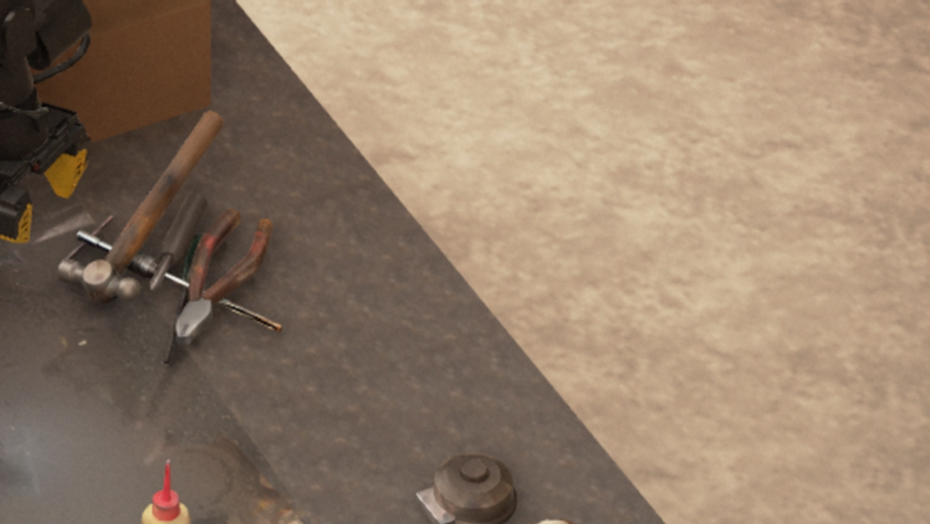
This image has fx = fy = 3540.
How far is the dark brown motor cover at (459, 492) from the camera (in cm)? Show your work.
True size ≈ 8.9 cm
Endpoints: (416, 492), (516, 492)
Size in the image = 516 - 416 = 100 px
Depth = focal length · true size / size in the image = 3540 · 8.9 / 100 = 315.1 cm
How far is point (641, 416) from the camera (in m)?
3.91
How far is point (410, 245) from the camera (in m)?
3.41
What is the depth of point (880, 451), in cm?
388.2
